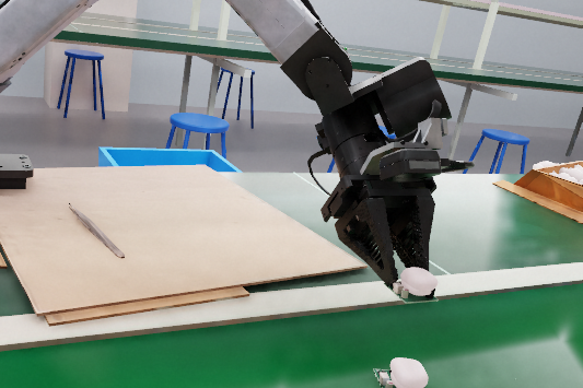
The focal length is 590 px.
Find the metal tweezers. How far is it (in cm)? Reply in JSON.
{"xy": [78, 213], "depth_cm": 70.8}
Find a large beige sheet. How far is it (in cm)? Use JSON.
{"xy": [62, 272], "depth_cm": 58.0}
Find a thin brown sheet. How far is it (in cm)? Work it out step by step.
Position in the image: (223, 294)
Endpoints: (46, 321), (247, 291)
Size in the image = √((247 − 46)² + (321 − 291)²) = 203 px
True size ≈ 19.9 cm
Depth = focal length × true size ÷ size in the image = 590 × 19.9 ÷ 203 = 57.8 cm
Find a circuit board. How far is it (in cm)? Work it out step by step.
Position in the image: (412, 377)
Endpoints: (376, 377), (427, 380)
Size in the image = √((427 − 376)² + (380 − 377)²) = 51 px
True size ≈ 4.4 cm
Depth = focal length × true size ÷ size in the image = 590 × 4.4 ÷ 51 = 50.9 cm
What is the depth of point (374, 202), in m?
0.554
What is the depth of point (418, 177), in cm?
54.4
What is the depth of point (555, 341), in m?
0.623
